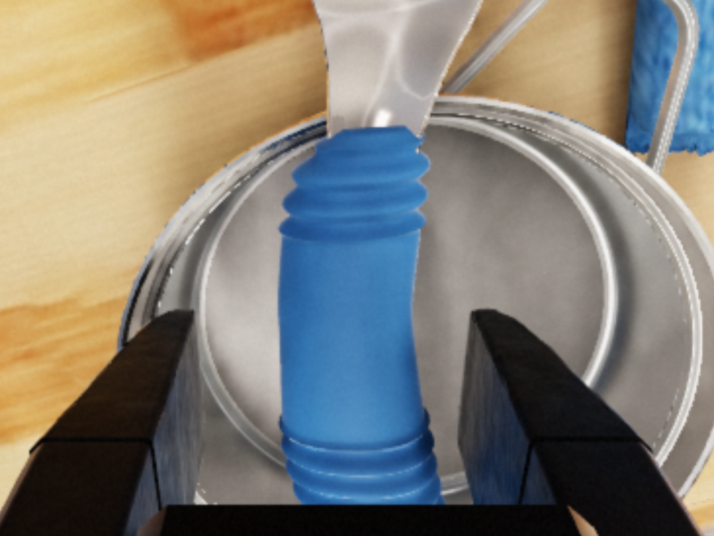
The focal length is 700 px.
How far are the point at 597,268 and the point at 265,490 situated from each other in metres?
0.08

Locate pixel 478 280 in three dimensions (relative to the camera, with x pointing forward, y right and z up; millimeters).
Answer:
(140, 23, -3)

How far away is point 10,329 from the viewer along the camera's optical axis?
0.464 ft

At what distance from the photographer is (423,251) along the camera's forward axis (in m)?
0.14

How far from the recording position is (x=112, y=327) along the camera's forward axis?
14.2 cm

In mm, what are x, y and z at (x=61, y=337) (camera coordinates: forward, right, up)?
(142, -63, -15)

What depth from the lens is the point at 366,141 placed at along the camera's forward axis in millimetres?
91

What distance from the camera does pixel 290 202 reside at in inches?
3.79

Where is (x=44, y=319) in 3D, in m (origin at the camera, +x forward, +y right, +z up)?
(0.141, -0.066, -0.011)

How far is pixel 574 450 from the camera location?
7.9 cm

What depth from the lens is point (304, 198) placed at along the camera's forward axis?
0.10 m

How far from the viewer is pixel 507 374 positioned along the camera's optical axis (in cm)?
9.3

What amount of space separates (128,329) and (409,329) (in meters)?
0.04

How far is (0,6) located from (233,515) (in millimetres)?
111

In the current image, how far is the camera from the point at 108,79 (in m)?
0.12
